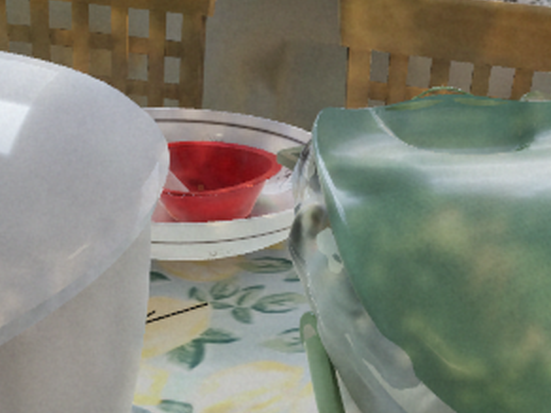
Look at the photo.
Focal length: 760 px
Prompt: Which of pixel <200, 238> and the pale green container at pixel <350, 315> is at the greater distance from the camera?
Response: pixel <200, 238>

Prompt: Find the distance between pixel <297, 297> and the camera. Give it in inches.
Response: 27.1 inches

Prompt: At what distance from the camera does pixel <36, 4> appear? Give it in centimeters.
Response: 127.1 centimeters

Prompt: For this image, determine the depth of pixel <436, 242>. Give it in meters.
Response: 0.261 meters

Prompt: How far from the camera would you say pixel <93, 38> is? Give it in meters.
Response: 1.281 meters

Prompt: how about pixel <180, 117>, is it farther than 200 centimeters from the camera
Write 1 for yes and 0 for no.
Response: 0

